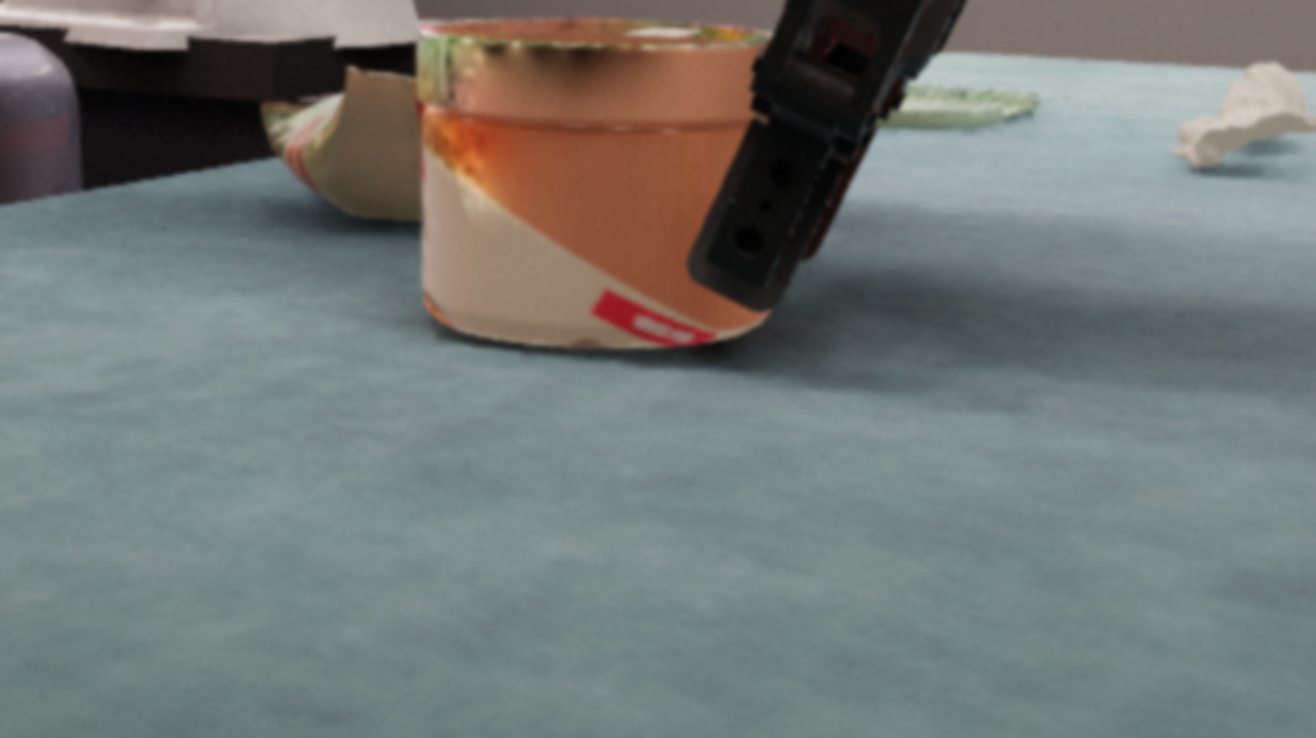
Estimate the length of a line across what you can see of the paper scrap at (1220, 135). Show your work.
Physical size ≈ 4.9 cm
Opposite edges: (1169, 153), (1299, 110)
Size in pixels = √((1299 - 1169)² + (153 - 110)²) = 137 px
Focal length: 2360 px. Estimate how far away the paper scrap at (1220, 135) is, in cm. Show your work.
Distance = focal length × physical size / size in pixels = 2360 × 4.9 / 137 = 84.4 cm
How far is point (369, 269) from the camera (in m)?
0.62
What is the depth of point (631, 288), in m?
0.51
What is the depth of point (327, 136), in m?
0.67
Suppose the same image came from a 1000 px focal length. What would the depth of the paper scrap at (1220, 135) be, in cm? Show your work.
Distance = focal length × physical size / size in pixels = 1000 × 4.9 / 137 = 35.8 cm
